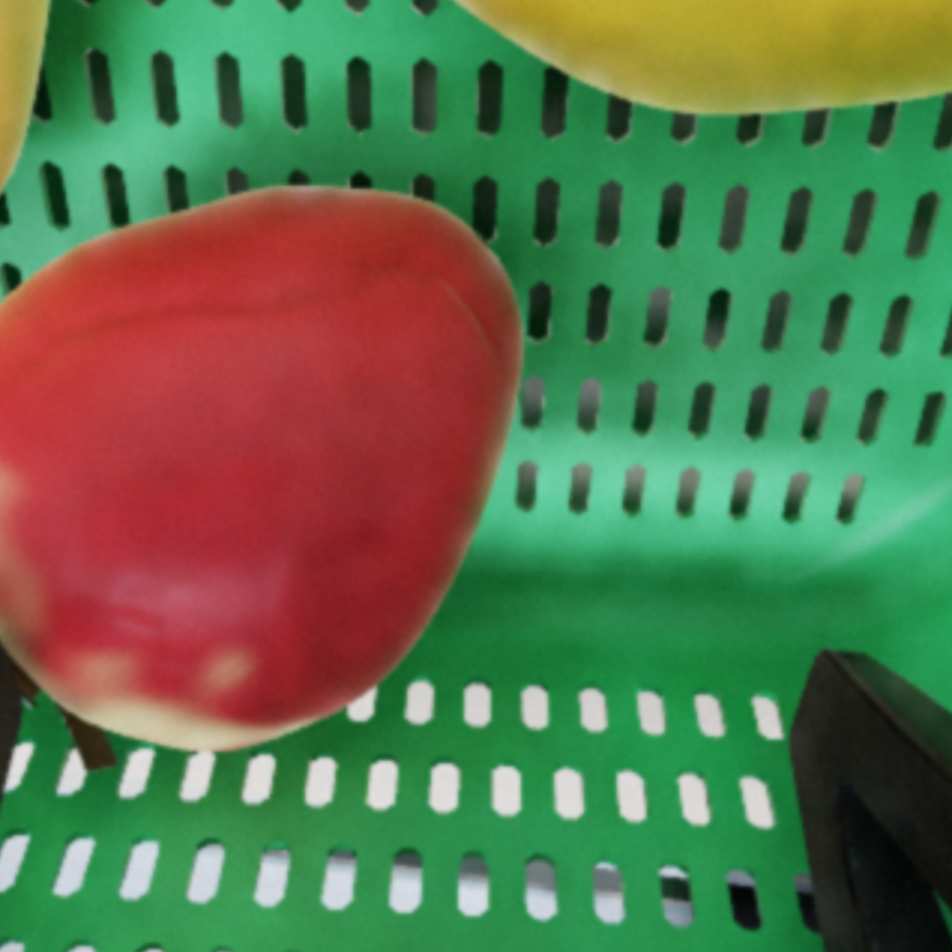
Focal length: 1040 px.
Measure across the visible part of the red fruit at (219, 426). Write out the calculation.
True size ~ 4.9 cm
Edge pixels: (186, 209), (267, 738)
Size in the image = sqrt((267 - 186)**2 + (738 - 209)**2) = 535 px
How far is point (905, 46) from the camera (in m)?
0.063
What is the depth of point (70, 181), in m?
0.116
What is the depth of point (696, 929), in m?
0.110
